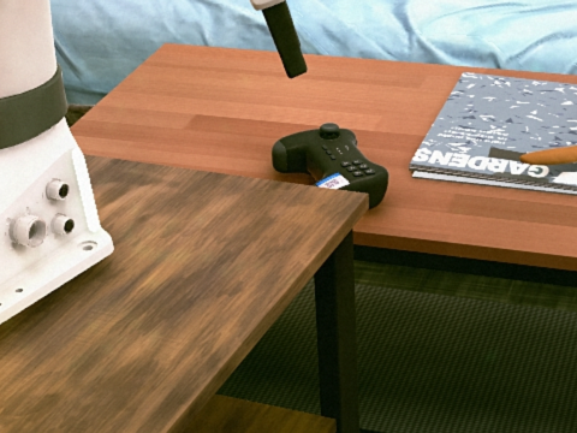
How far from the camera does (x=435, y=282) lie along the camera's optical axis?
2177mm

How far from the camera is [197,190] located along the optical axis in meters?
1.207

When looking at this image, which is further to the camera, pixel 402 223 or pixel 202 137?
pixel 202 137

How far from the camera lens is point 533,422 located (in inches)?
62.68

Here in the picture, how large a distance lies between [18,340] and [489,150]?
2.199ft

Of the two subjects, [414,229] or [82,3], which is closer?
[414,229]

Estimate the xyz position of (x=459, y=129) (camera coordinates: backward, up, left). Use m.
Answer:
(-1.542, 0.100, -0.196)

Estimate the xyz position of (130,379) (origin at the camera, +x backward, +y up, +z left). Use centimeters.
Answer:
(-93.7, -11.3, 10.9)

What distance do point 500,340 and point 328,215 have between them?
66.5cm

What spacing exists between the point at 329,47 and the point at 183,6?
255 millimetres

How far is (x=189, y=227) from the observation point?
1142 mm

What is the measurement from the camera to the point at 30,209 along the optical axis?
1.018 m

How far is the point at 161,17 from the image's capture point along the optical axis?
2114 mm

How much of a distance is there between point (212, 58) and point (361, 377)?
46.3 centimetres

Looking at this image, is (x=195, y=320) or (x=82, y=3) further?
(x=82, y=3)

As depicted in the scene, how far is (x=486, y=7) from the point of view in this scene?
6.590 ft

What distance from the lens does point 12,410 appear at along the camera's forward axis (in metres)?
0.911

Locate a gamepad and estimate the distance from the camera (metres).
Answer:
(316, 158), 1.422 metres
